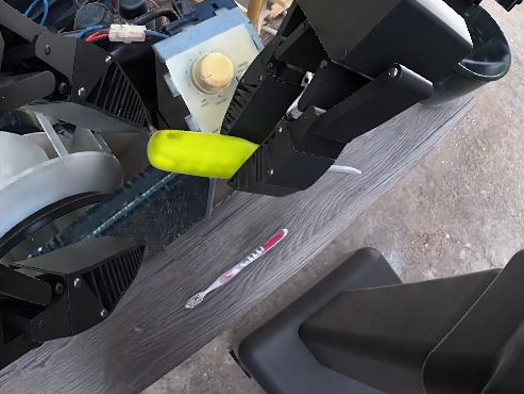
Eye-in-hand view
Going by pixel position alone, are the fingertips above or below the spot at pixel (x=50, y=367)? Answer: Above.
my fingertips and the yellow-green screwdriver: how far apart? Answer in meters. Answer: 0.054 m.
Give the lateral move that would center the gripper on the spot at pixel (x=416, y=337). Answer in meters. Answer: Right: 0.202 m.
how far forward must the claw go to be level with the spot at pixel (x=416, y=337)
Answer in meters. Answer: 0.282 m.
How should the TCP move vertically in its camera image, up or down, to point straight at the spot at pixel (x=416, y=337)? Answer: Down.
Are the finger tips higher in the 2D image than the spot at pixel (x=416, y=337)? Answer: Yes.
